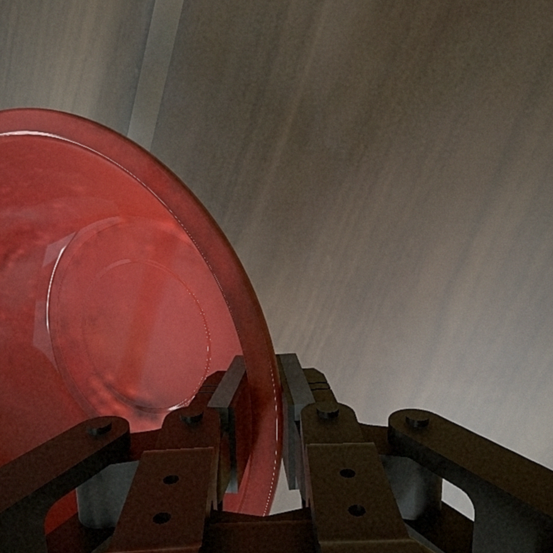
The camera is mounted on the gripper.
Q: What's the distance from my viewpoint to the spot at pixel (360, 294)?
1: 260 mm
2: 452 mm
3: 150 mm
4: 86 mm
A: 1: 260 mm
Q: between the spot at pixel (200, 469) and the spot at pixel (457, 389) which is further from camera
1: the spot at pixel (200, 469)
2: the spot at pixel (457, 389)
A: 2: the spot at pixel (457, 389)
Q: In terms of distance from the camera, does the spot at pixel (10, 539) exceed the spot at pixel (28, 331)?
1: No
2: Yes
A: 1: No
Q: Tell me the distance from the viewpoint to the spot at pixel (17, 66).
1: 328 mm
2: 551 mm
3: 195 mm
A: 1: 328 mm
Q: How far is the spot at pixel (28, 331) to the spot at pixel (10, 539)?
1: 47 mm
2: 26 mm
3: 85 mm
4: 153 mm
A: 4: 153 mm
